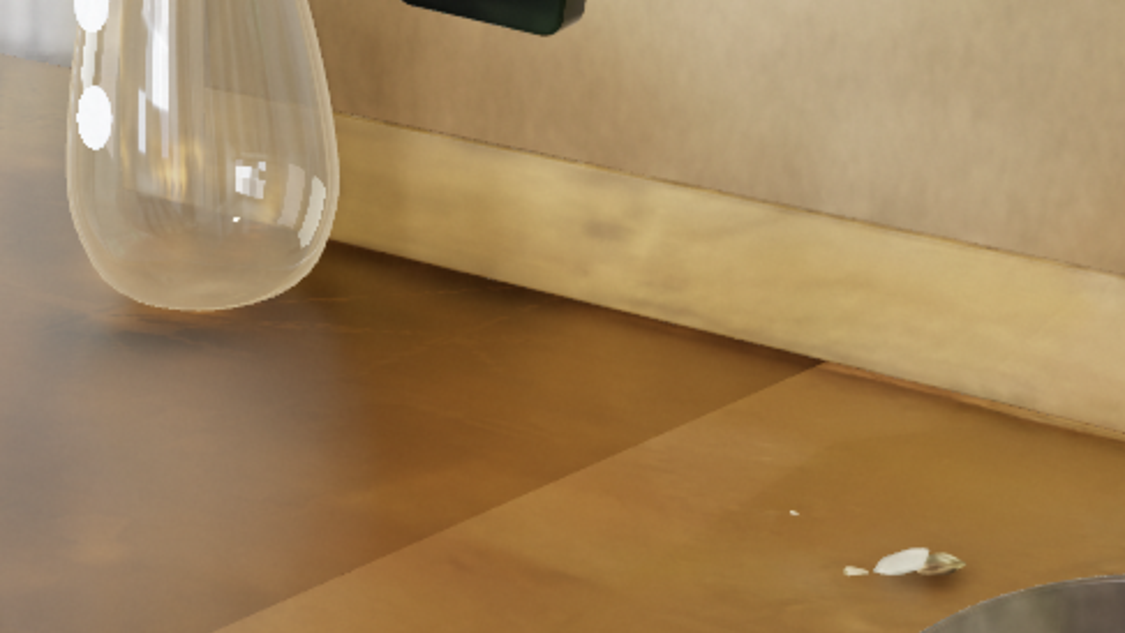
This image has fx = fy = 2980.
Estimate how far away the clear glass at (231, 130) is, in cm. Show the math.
True size ≈ 7.6 cm
Edge pixels: (67, 130), (334, 130)
Size in the image = 334 - 67 = 267 px
Depth = focal length × true size / size in the image = 2980 × 7.6 / 267 = 84.8 cm
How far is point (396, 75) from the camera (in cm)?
91.3
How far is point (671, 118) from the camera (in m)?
0.85
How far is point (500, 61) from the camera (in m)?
0.89
